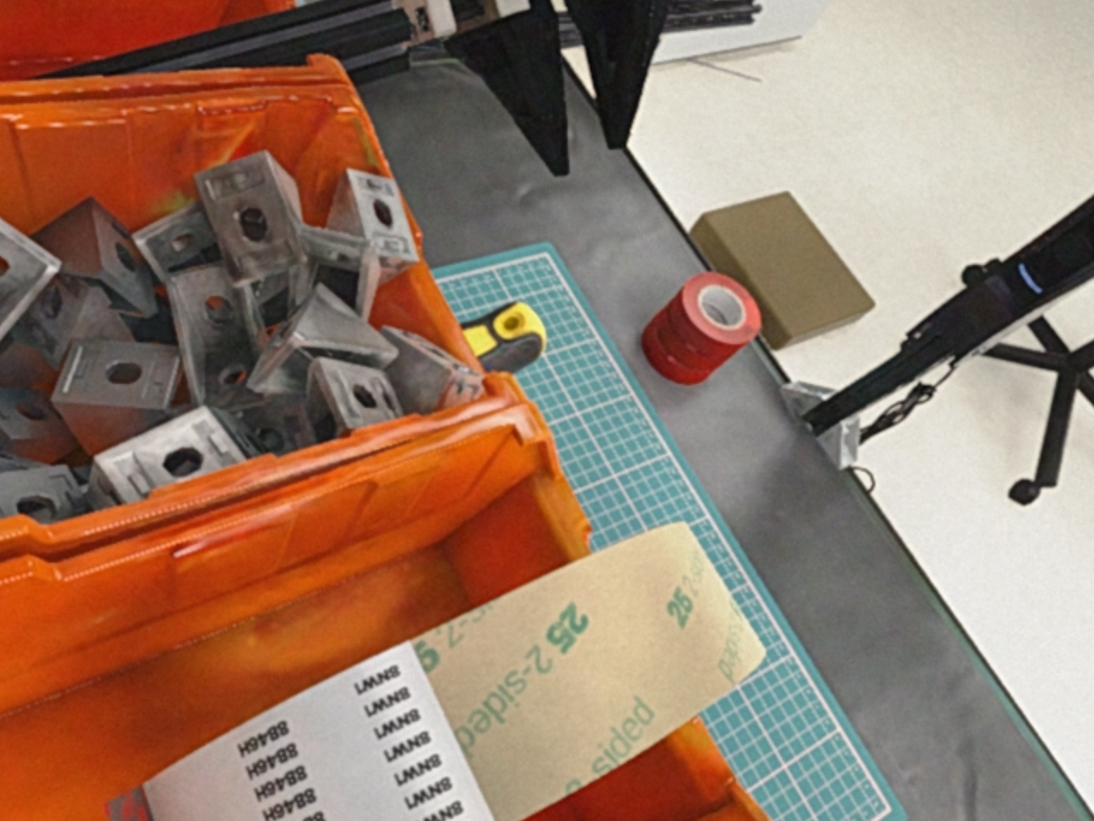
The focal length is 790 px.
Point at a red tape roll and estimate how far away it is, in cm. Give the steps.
Pixel: (699, 288)
Edges: (684, 285), (744, 344)
Span in the image = √((744 - 684)² + (344 - 285)²) = 84 px
True span ≈ 5.8 cm
Depth = focal length × true span / span in the image = 790 × 5.8 / 84 = 54.5 cm
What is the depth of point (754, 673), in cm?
48.9
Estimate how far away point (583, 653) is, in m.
0.106
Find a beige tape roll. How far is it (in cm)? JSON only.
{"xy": [374, 814], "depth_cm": 9.8}
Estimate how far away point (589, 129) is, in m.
0.689
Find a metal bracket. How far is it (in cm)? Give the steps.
Pixel: (229, 200)
Edges: (236, 160), (277, 273)
Span in the image = √((277 - 236)² + (273 - 160)²) = 120 px
True span ≈ 2.9 cm
Depth = focal length × true span / span in the image = 790 × 2.9 / 120 = 19.1 cm
